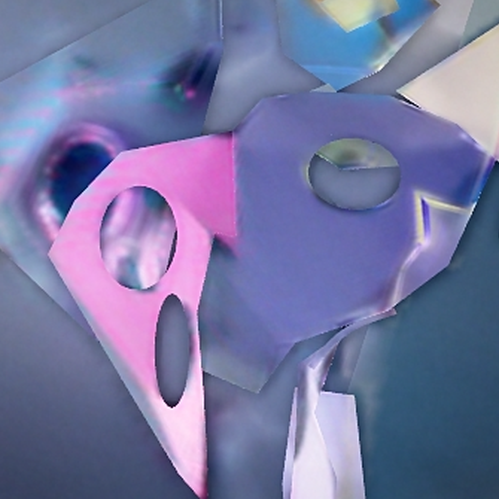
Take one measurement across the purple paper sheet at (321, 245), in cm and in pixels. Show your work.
Physical size ≈ 20.0 cm
Opposite edges: (260, 390), (385, 95)
Size in pixels = √((385 - 260)² + (390 - 95)²) = 320 px
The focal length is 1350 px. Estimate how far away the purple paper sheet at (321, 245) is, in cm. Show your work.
Depth = focal length × physical size / size in pixels = 1350 × 20.0 / 320 = 84.4 cm
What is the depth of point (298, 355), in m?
0.775
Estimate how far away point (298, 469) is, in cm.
74.3
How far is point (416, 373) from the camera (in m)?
0.772
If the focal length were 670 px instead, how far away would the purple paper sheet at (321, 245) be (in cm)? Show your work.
Depth = focal length × physical size / size in pixels = 670 × 20.0 / 320 = 41.9 cm
